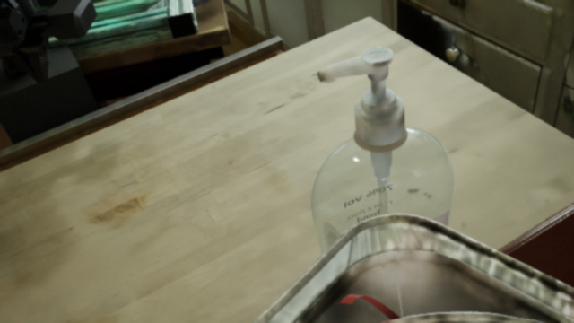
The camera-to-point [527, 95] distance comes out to 118.6 cm.
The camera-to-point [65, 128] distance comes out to 84.2 cm.
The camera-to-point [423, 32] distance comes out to 140.2 cm.
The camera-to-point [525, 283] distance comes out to 24.4 cm.
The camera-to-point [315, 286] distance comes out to 25.8 cm.
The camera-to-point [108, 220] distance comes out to 63.3 cm.
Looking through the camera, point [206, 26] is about 96.3 cm away.
